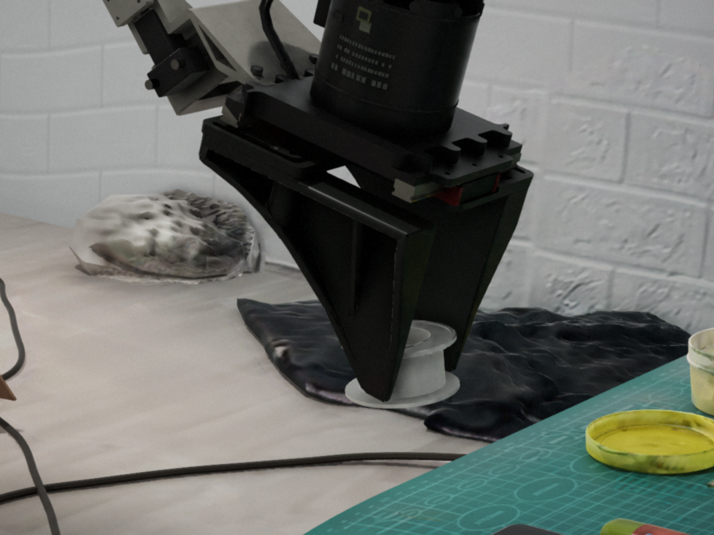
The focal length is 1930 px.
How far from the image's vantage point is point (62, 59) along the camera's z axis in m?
2.365

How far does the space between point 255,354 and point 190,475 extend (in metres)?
0.322

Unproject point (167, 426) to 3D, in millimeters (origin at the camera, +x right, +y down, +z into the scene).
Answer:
(-166, 140, 1697)

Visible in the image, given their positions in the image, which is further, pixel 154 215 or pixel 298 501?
pixel 154 215

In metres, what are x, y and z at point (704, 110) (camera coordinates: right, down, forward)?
(0.323, -0.146, 1.793)

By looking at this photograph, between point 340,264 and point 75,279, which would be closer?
point 340,264

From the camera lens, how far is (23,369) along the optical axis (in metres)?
1.854

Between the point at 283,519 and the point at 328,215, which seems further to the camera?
the point at 283,519

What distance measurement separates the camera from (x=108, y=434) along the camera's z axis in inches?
66.09

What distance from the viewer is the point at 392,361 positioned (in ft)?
2.437

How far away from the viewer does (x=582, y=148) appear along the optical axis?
1.886 metres

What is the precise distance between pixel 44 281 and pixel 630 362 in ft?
2.461

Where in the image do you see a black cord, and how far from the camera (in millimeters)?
(376, 457), 1599 millimeters

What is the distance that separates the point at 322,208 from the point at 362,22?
7.5cm

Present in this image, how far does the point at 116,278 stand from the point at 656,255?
64.0 centimetres

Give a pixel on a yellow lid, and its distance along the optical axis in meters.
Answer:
(642,453), 0.955 meters

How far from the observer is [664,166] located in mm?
1828

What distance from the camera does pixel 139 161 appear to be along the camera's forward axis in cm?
229.5

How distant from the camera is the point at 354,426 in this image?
169.0 centimetres
